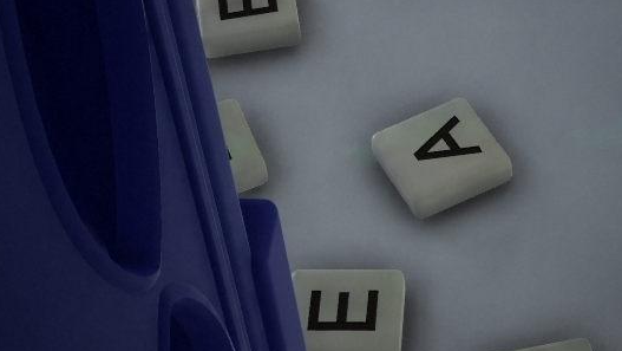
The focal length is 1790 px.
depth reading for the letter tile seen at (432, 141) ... 0.31 metres
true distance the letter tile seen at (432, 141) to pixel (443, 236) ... 0.02 metres
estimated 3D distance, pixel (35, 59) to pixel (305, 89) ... 0.17 metres
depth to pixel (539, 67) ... 0.33 metres
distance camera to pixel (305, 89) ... 0.33 metres
